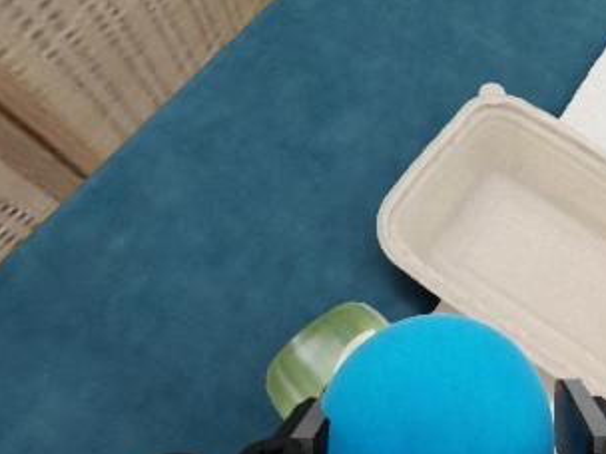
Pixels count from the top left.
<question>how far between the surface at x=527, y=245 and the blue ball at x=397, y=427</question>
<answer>Approx. 207 millimeters.</answer>
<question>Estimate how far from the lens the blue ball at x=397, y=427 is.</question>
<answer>Approx. 109 millimeters.</answer>
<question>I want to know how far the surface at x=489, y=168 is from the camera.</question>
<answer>Approx. 301 millimeters.</answer>
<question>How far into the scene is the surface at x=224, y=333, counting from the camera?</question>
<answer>Approx. 306 millimeters.</answer>
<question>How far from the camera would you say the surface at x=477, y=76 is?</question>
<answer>Approx. 346 millimeters.</answer>
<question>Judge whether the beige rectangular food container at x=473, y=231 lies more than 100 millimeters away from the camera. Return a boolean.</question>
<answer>True</answer>
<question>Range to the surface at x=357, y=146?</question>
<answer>Approx. 339 millimeters.</answer>
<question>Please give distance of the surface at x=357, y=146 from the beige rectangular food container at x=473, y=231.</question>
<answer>Approx. 98 millimeters.</answer>
